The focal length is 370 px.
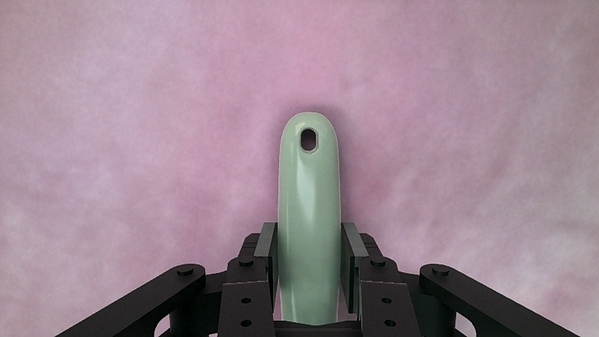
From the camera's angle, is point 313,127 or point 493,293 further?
point 313,127

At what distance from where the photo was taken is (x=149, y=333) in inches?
3.71

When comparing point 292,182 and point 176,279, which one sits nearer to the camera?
point 176,279

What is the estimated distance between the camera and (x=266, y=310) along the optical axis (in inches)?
3.36

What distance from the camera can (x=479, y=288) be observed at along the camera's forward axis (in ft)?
0.343

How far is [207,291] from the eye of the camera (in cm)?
11.2

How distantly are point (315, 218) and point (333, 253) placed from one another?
1.5 centimetres

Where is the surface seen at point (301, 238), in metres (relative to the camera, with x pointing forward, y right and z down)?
(0.144, 0.001, 0.027)

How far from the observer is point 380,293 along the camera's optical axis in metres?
0.092

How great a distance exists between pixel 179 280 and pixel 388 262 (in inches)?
2.57

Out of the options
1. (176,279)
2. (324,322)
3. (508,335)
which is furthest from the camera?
(324,322)

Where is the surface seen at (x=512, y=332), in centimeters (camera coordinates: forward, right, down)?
(8.6, 5.0, 3.8)

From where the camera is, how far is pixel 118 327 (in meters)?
0.087

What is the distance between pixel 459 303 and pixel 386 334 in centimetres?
3.4

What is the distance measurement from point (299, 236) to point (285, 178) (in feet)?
0.080

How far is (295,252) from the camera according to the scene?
0.472ft

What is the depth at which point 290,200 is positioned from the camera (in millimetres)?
148

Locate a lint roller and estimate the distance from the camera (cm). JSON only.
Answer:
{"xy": [318, 259], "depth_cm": 14.3}
